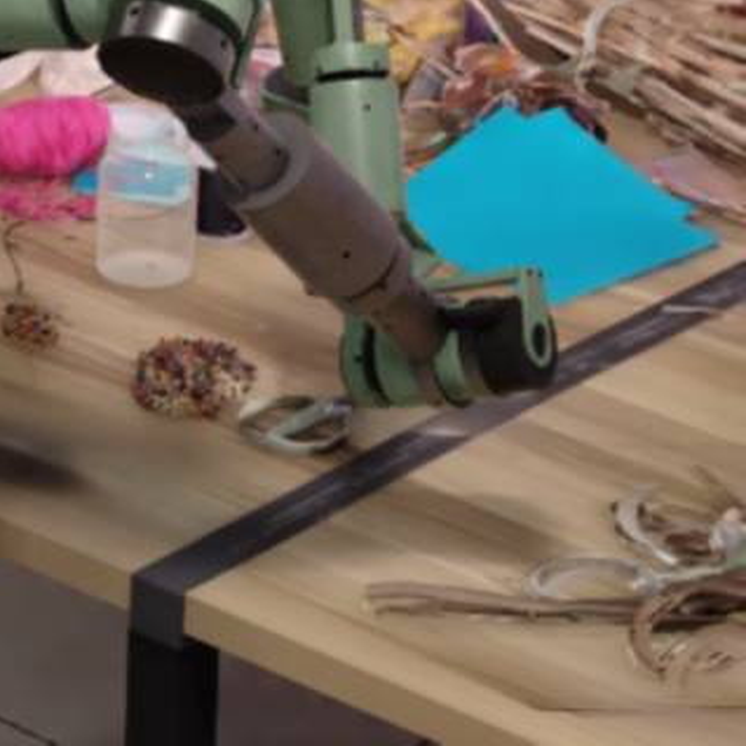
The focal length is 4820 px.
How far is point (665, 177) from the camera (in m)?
4.069
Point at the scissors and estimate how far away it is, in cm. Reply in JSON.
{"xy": [336, 411], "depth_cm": 361.3}
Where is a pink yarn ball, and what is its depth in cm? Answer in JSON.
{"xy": [38, 123], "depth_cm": 400.8}
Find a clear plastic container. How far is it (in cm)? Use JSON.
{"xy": [130, 216], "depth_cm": 380.6}
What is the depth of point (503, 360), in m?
3.233
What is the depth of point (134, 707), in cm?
342.1
